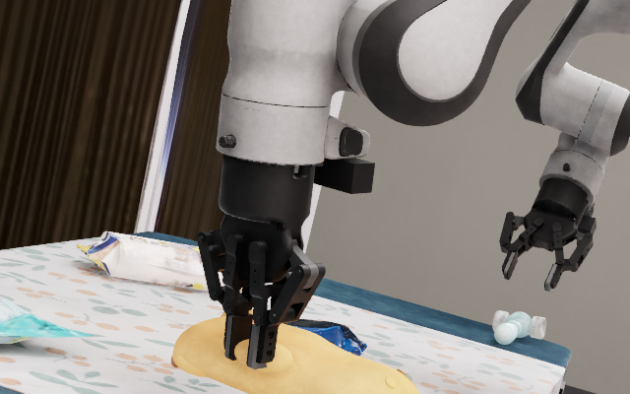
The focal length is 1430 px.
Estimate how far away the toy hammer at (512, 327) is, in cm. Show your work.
True size ≈ 8.0 cm
Edge pixels: (492, 327), (546, 327)
Apparent size = 546 - 492 = 54 px
Distance from the camera = focal length · true size / apparent size = 1430 · 8.0 / 54 = 211.9 cm
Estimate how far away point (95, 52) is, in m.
2.358
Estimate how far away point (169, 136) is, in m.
2.581
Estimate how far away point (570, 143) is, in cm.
219.7
